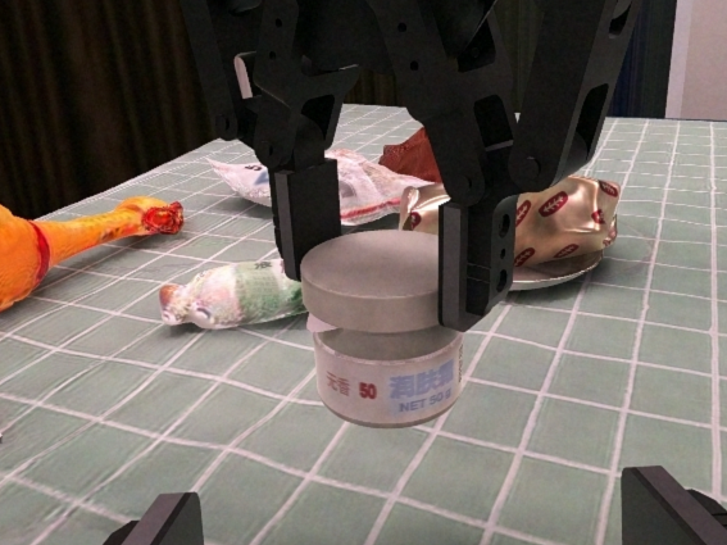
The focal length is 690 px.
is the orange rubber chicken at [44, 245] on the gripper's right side nope
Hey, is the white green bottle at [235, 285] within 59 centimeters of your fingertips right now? yep
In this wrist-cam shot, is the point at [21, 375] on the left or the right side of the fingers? Hmm, left.
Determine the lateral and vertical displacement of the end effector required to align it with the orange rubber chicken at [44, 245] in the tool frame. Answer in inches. Shift 9.1 inches to the left and 1.3 inches up.
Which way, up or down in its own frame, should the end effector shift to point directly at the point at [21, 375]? In the gripper's own frame, pointing straight at the point at [21, 375] requires the gripper to move down.
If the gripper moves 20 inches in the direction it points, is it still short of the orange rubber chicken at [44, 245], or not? nope
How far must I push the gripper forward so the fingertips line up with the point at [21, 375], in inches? 8.8 inches more.
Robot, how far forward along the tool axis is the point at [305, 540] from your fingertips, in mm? The point at [305, 540] is 103 millimeters ahead.
